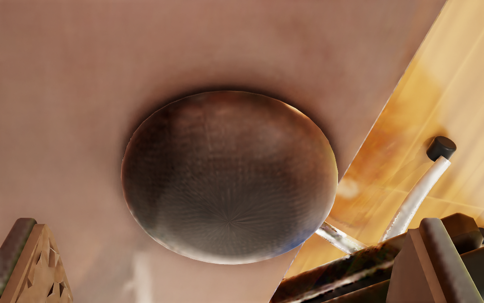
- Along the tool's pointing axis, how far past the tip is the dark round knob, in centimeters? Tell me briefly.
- 1.5 centimetres.
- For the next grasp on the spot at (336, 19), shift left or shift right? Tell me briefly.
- Right.
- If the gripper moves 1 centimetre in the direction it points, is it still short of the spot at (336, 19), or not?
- Yes.
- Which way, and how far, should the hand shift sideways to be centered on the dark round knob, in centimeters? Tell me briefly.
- Approximately 0.3 centimetres to the right.
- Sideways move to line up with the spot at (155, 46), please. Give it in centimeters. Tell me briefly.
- My estimate is 1.6 centimetres to the left.
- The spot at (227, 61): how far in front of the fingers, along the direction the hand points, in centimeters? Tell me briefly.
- 2.9 centimetres.
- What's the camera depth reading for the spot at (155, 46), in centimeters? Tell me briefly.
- Maybe 10.3 centimetres.
